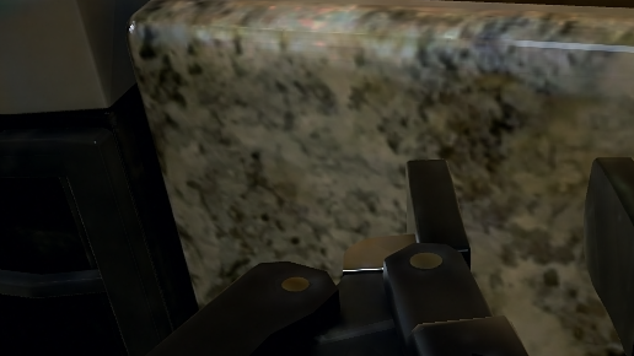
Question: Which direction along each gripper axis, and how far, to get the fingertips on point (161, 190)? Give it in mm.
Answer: 120 to the left / 94 down / 219 forward

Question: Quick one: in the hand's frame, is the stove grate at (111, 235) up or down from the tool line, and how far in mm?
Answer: 89 down

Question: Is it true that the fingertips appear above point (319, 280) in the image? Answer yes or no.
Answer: yes

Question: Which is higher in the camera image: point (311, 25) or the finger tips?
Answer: point (311, 25)

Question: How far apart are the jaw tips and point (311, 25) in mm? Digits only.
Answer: 160

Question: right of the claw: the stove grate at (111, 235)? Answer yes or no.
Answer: no

